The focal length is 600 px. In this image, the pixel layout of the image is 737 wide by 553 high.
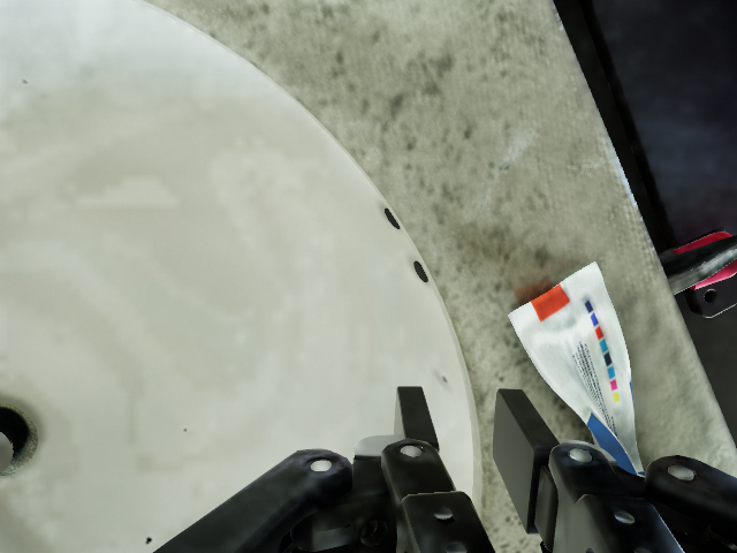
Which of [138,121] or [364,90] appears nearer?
[364,90]

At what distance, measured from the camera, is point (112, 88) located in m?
0.309

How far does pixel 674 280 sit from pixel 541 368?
0.431 feet

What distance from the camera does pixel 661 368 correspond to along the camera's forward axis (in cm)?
29.1

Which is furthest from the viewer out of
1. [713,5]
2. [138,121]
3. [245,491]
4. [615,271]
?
[713,5]

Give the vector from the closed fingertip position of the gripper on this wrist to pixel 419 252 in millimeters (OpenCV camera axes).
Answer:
(-3, -51, 94)

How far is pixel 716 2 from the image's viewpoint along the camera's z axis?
0.358m

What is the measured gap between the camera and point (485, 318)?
0.893ft

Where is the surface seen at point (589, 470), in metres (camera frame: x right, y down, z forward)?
(0.044, 0.038, 0.119)

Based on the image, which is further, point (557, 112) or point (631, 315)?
point (631, 315)

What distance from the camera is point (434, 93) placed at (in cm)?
24.8

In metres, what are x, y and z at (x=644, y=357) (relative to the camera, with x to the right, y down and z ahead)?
(0.132, 0.039, 0.288)

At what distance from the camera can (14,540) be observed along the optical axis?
40.5 cm

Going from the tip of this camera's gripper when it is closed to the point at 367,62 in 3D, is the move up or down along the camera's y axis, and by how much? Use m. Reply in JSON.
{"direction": "up", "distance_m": 0.127}

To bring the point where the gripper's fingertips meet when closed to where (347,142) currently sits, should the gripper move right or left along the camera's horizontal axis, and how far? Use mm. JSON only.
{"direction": "left", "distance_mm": 34}

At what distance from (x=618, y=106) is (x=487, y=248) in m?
0.175

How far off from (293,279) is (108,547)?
0.233 meters

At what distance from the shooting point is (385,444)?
0.138 metres

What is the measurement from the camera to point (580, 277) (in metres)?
0.271

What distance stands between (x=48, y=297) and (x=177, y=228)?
9.6cm

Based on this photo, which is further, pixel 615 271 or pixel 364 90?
pixel 615 271

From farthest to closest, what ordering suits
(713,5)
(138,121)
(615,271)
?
(713,5) > (138,121) > (615,271)

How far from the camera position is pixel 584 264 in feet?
0.898

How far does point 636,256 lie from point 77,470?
378 millimetres

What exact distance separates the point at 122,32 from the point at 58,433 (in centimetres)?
27.3

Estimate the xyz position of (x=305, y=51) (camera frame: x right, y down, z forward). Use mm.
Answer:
(-25, -89, 237)

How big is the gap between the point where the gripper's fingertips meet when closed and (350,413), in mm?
224
